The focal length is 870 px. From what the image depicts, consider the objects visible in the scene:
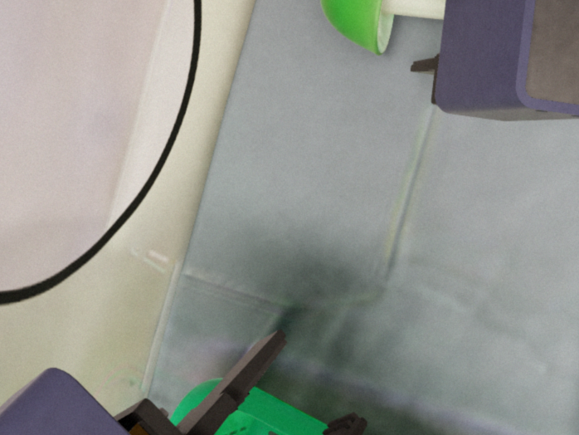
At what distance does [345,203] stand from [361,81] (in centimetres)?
8.4

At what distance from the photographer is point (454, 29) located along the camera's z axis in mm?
400

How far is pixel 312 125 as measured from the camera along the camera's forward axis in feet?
1.945

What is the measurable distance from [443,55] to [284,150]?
204 millimetres

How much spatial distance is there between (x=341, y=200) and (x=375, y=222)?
0.091 feet

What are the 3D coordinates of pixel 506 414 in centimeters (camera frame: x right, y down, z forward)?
(14.6, 13.2, 58.3)

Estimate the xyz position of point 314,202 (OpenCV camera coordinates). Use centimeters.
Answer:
(1.7, -1.0, 59.5)

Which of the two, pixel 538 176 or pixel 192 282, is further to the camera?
pixel 192 282

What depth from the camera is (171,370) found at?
61.6 centimetres

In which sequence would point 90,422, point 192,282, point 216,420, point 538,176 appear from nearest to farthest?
point 90,422
point 216,420
point 538,176
point 192,282

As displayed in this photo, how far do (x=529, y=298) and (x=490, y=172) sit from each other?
0.088 metres

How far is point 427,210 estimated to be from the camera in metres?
0.584

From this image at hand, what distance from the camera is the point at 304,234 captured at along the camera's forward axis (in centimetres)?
59.7

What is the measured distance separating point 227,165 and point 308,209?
6.3cm

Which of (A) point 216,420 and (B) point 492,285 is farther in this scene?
(B) point 492,285

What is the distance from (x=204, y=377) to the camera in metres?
0.613

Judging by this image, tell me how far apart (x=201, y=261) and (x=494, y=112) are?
11.24 inches

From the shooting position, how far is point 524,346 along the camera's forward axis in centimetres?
57.9

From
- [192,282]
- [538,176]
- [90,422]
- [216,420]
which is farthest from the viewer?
[192,282]

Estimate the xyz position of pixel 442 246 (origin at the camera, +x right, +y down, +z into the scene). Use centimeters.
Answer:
(10.3, 2.0, 58.4)

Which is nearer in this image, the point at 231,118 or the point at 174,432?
the point at 174,432

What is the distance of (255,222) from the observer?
60.2cm

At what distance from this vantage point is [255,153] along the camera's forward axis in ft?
1.968
